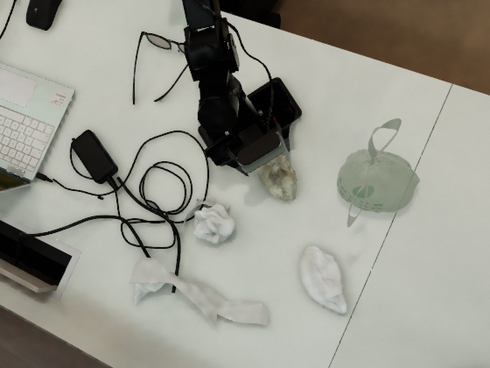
> How far is the plastic bag located at (379, 173) located from the crumpled white tissues located at (147, 272)? Round it. Tell me briefly.
Around 17 inches.
> How far off is the tissue located at (325, 284) from the black power adapter located at (85, 152)? Round it. Tell me briefly.
I'd say 21 inches.
> More than 4.4 inches wide: is that true of the black power adapter?
No
> Which is the more distant of the tissue located at (325, 284) and the black power adapter? Tell me briefly.
Probably the black power adapter.
> Before the grasp: does the tissue located at (325, 284) fit within a 6 inches grip aperture?
Yes
